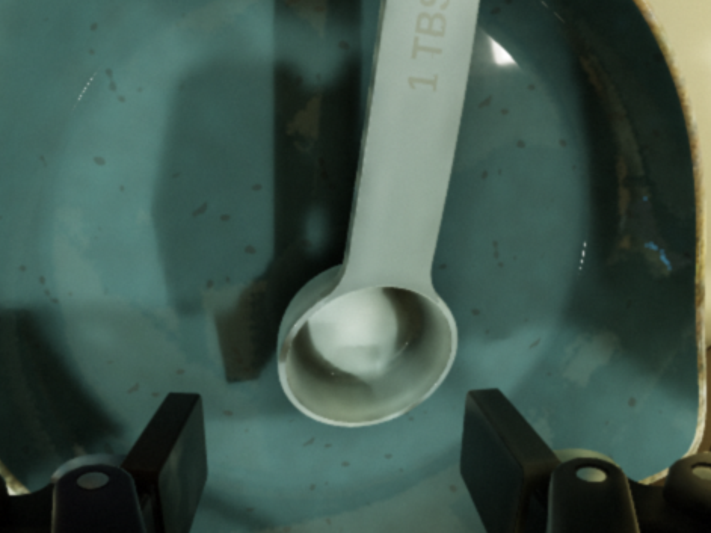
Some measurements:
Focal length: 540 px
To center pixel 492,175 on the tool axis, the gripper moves four centimetres to the right and six centimetres up.
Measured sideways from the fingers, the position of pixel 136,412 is five centimetres to the left.
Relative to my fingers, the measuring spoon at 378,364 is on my right.
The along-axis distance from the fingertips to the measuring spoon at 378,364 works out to two centimetres.
